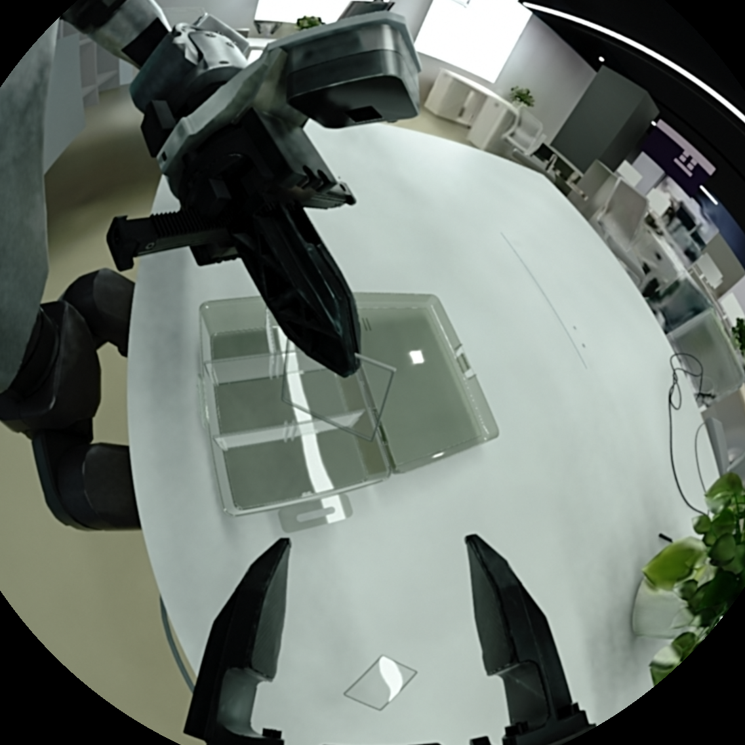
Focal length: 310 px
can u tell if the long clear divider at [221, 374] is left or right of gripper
Left
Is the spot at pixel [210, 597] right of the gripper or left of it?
Left
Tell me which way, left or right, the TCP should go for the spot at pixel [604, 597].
Right
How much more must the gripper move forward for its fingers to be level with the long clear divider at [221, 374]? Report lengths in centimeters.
13.7 cm
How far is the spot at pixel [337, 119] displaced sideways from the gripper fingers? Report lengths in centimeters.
Left 1.6 cm
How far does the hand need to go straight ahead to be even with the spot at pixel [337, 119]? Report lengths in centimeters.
6.8 cm
